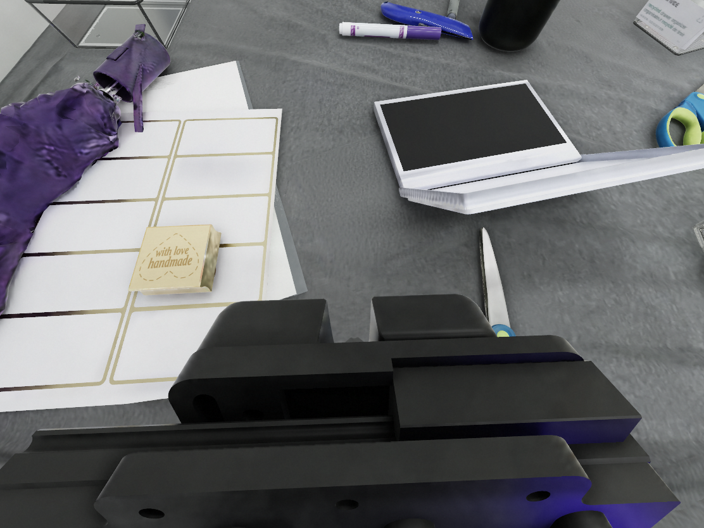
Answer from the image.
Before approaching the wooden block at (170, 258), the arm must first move 5 in to the left and 1 in up.
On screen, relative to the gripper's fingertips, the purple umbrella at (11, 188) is higher.
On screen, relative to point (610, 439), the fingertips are higher.
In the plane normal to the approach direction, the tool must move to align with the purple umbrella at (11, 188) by 11 in to the left and 2 in up.
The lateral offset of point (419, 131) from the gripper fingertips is 3 in to the right.
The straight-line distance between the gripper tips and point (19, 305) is 11 in.
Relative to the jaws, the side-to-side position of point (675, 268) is 11 in to the right.
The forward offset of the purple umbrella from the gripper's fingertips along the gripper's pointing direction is 4 in.
